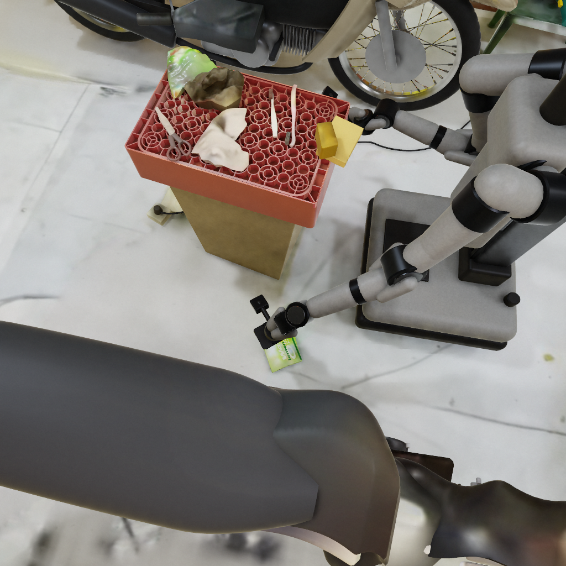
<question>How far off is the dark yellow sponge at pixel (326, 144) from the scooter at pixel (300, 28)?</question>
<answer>2.9 ft.</answer>
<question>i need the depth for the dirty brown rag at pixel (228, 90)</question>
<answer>3.3 ft.</answer>
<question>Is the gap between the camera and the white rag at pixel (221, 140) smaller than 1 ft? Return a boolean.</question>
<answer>False</answer>
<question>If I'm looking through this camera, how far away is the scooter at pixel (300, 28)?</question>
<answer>5.2 ft.</answer>
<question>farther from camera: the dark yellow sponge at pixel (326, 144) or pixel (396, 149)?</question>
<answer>Pixel (396, 149).</answer>
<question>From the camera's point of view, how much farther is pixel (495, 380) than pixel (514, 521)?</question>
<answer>2.2 ft.</answer>
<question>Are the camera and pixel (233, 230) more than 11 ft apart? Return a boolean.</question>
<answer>False</answer>
